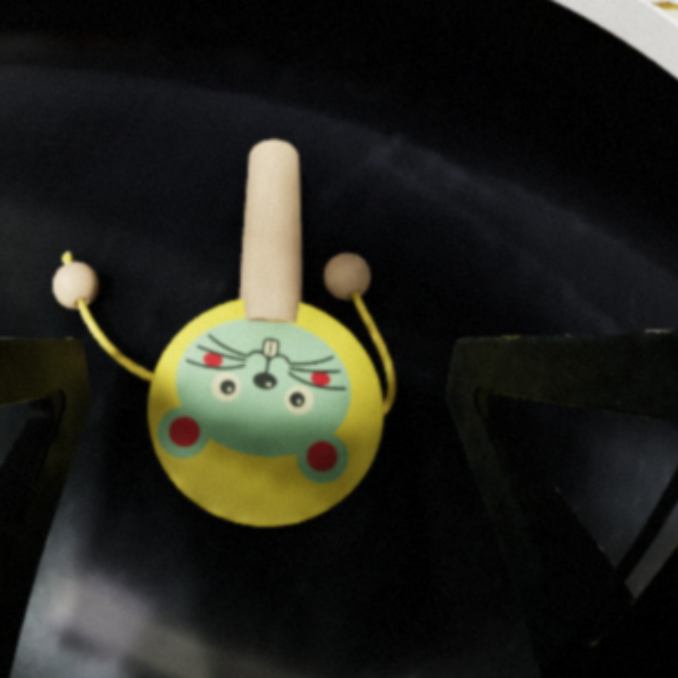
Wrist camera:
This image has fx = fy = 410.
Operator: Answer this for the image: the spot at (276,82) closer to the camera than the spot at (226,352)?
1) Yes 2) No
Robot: 2)
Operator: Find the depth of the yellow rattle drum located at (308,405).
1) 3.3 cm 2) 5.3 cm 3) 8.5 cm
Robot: 3)
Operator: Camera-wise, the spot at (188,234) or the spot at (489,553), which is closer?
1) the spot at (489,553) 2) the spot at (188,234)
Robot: 1)
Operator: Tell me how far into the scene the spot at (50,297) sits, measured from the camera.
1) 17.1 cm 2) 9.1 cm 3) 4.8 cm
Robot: 2)
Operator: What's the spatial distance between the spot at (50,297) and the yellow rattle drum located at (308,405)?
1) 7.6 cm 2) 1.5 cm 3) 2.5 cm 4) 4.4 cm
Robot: 1)
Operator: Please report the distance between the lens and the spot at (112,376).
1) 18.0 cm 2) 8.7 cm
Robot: 2)
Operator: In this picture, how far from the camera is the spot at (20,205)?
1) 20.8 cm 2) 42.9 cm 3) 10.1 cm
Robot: 3)
